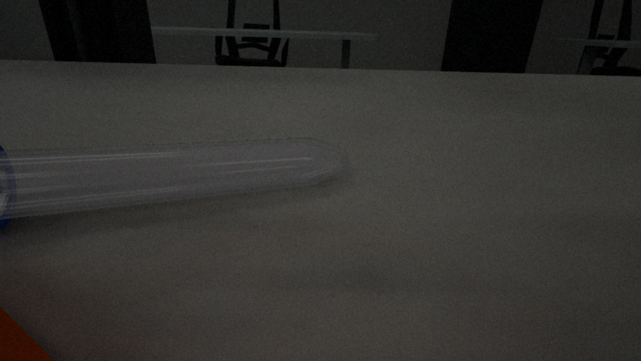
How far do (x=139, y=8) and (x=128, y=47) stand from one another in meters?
0.08

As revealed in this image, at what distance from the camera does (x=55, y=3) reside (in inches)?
18.15

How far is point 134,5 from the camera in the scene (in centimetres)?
51.5

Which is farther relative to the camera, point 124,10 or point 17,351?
point 124,10

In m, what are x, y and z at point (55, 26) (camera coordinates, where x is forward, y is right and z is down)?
(0.464, -0.359, -0.209)

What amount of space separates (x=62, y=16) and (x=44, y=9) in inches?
0.78

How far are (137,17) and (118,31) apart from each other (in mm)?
57

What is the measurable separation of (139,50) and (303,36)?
4.629ft

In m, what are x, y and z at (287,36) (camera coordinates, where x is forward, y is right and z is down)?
(1.812, -0.174, -0.760)

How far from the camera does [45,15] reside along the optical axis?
1.505 ft

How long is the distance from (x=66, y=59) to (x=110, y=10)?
0.10m

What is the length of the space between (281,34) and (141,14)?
1.37 meters

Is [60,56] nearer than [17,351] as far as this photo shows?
No

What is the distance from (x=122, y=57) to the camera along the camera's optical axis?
49.4 cm

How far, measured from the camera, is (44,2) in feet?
1.48

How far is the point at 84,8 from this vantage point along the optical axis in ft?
1.53

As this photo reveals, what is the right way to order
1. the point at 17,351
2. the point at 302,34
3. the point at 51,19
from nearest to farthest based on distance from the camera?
1. the point at 17,351
2. the point at 51,19
3. the point at 302,34

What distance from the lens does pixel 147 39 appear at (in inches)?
21.80

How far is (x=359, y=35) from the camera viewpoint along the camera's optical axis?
1817 millimetres

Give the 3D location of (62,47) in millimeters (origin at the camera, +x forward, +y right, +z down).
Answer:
(477, -358, -185)

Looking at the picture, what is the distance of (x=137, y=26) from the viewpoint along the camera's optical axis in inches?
20.60

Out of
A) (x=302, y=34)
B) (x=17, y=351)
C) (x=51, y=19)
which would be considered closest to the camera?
(x=17, y=351)

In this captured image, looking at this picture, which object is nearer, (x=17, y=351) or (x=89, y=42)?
(x=17, y=351)
